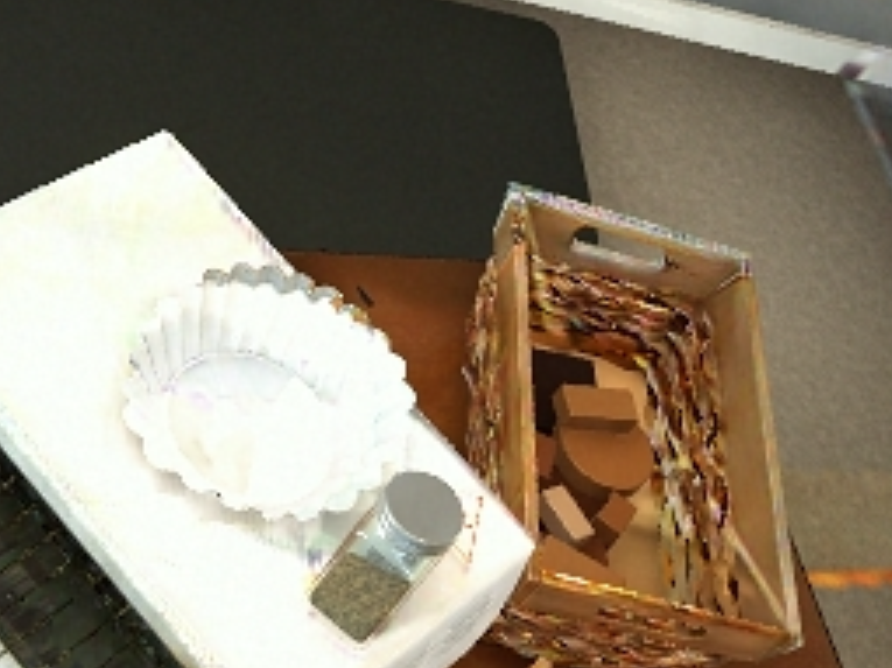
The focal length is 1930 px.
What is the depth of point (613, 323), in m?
1.43
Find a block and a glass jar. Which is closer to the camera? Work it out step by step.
Block: at (589, 403), depth ~ 133.7 cm
Glass jar: at (369, 585), depth ~ 96.1 cm
Depths: 96.1 < 133.7
Closer to the camera: glass jar
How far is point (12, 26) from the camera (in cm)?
249.6
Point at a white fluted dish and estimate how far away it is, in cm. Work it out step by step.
Position in the image: (348, 417)
Edges: (140, 327), (398, 456)
Size in the image = sqrt((398 - 140)**2 + (456 - 327)**2) = 288 px
Physical size ~ 15.4 cm
Distance = focal length * physical size / size in the image = 1930 * 15.4 / 288 = 103.2 cm
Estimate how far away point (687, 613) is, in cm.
119.2
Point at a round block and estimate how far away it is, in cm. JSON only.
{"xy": [603, 452], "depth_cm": 134.2}
